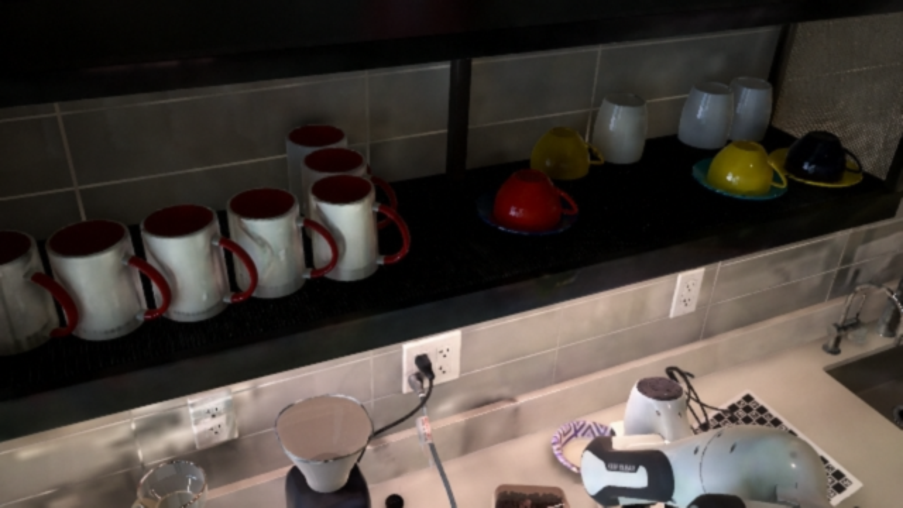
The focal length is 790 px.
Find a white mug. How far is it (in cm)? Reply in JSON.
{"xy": [188, 232], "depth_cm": 90.8}
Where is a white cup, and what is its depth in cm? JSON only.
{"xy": [611, 126], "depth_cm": 126.3}
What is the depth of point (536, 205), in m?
1.057
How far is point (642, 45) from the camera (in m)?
1.318
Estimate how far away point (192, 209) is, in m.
0.894
